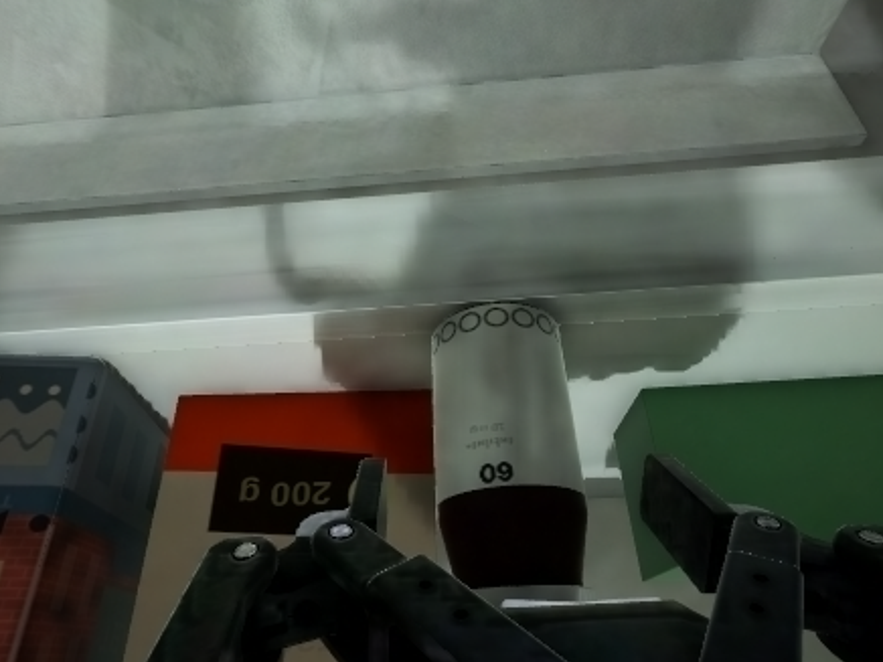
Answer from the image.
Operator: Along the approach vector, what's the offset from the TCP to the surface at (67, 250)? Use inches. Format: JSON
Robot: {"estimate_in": 2.8}
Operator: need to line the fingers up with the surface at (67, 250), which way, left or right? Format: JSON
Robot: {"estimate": "left"}
